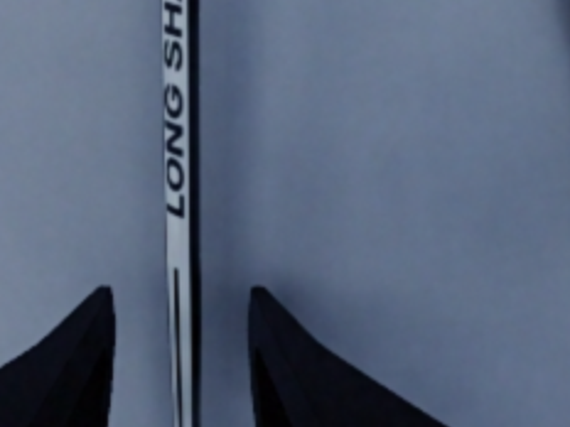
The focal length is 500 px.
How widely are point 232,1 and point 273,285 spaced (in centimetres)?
7.0

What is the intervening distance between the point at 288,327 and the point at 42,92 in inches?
3.62

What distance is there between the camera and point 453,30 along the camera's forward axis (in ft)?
0.327

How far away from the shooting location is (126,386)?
14.4 centimetres

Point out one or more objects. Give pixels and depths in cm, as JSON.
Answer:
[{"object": "black racket", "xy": [180, 101], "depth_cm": 8.7}]

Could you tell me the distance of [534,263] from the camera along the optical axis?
0.110 metres

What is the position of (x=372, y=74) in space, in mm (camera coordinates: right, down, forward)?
(20, -30, 106)

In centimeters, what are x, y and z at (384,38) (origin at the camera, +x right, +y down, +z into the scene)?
(2.3, -3.8, 10.3)

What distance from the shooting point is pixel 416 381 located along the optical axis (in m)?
0.124

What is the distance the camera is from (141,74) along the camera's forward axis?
116 mm

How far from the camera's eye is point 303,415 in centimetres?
6.9

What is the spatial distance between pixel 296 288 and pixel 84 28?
8.6cm

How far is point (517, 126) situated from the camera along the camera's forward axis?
4.04 inches

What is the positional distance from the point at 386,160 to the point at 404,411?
2.41 inches

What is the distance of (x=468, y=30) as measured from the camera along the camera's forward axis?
0.325 feet

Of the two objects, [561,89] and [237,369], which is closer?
[561,89]

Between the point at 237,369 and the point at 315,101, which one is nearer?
the point at 315,101
